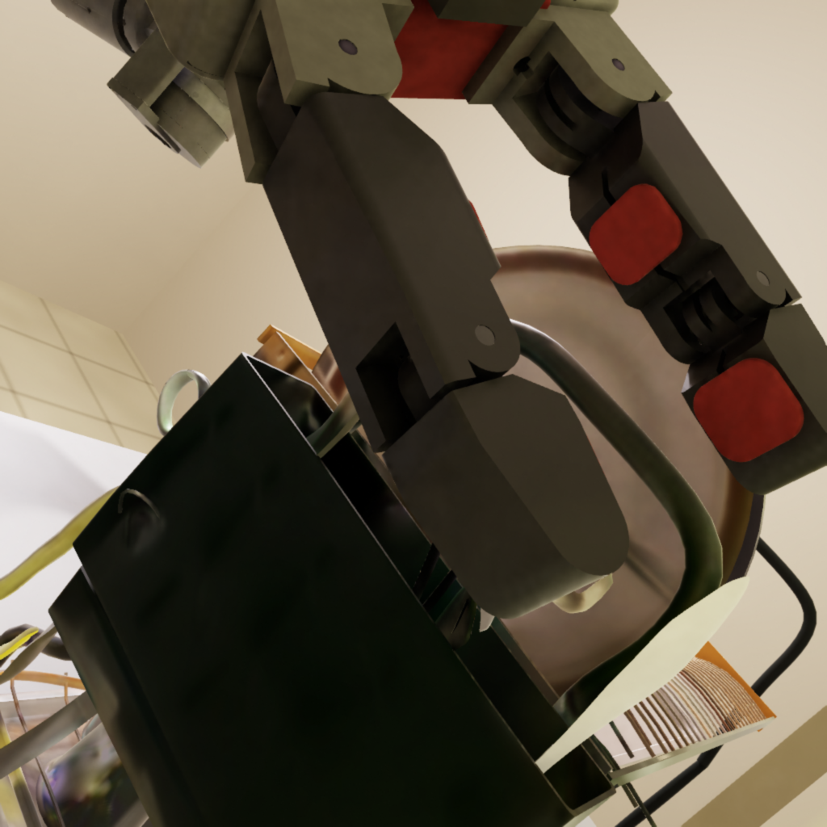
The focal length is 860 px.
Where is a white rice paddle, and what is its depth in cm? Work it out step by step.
Location: (670, 644)
Opposite edges: (567, 753), (744, 576)
Size in pixels = sqrt((744 - 567)**2 + (753 - 576)**2) = 250 px
Real size ~ 7.9 cm
Depth = focal length * real size / size in pixels = 860 * 7.9 / 250 = 27.2 cm
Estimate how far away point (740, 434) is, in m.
0.291
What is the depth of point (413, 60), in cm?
30.0
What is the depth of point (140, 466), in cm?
37.2
